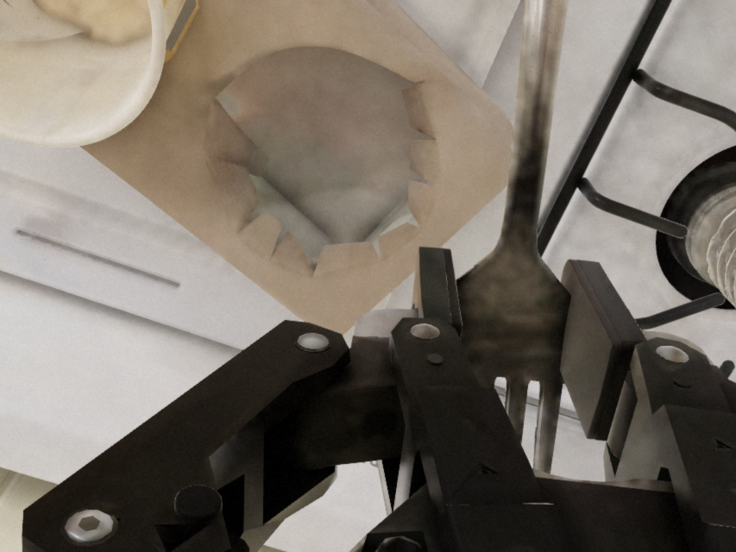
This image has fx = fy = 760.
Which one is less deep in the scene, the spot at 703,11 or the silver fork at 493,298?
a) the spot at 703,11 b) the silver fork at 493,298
b
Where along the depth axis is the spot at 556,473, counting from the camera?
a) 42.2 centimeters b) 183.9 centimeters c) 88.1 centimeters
a
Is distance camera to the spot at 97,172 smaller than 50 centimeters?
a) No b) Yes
b
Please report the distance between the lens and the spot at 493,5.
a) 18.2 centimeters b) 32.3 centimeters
b
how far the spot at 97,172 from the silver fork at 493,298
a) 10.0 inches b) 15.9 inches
a
